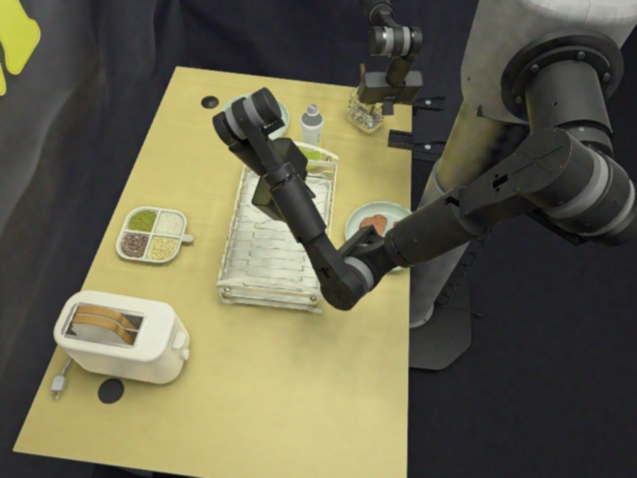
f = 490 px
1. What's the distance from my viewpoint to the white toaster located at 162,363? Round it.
96cm
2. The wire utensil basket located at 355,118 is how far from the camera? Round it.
148cm
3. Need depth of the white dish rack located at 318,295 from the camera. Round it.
109cm
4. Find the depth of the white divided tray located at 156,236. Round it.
123cm
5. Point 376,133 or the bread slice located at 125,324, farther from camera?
Point 376,133
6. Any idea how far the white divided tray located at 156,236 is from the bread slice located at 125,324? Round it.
33cm
